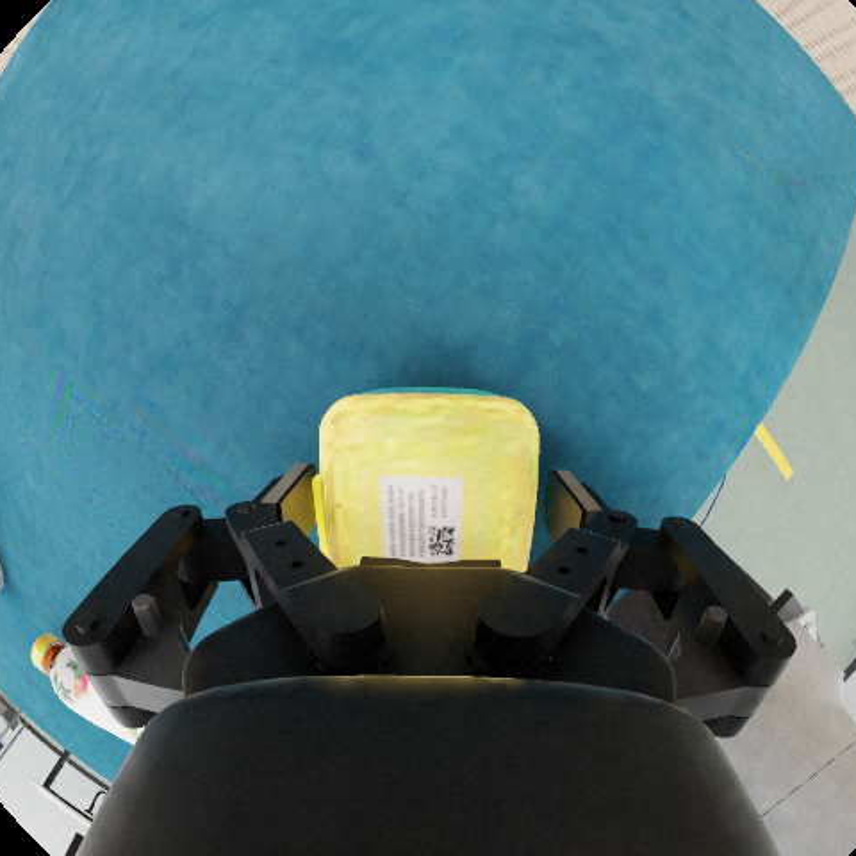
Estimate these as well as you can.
(1) what's the side-to-side gap from the fingers to pixel 658,639
a. 0.21 m to the left
b. 0.21 m to the right
Solution: b.
(2) how far do the fingers have to go forward to get to pixel 658,639
a. 0.03 m
b. 0.10 m
c. 0.06 m
d. 0.02 m
Solution: b.
(3) Determine, in the wrist camera frame, whether the TCP must shift up or down to point straight at pixel 658,639.
a. up
b. down
Solution: b.
